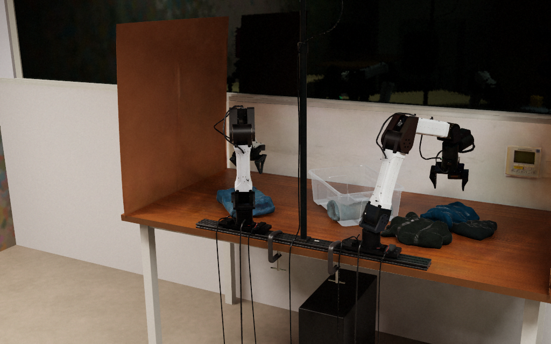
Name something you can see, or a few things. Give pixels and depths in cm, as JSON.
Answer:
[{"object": "folded light blue jeans", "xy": [331, 212], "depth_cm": 250.5}, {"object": "folded black garment", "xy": [432, 233], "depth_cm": 220.0}]

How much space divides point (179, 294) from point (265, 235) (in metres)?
1.38

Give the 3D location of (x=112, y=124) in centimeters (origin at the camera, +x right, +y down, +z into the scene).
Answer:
(-93.1, -26.8, 356.6)

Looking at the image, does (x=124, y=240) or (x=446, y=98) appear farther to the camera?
(x=124, y=240)

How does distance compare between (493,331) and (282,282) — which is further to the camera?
(282,282)

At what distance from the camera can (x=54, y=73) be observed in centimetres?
373.9

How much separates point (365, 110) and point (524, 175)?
732 mm

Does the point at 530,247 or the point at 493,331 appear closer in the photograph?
the point at 530,247

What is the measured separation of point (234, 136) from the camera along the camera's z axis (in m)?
2.19

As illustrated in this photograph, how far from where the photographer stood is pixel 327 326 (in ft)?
7.96

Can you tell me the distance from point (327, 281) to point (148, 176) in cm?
89.3

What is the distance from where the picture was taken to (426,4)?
264.4 cm

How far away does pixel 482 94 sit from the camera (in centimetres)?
263.1

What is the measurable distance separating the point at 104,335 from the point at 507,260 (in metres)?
1.96

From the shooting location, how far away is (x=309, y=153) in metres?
3.02

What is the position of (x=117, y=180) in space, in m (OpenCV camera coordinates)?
(-0.926, 0.049, 3.655)

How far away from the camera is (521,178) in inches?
102.02

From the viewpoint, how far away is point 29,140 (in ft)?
12.84
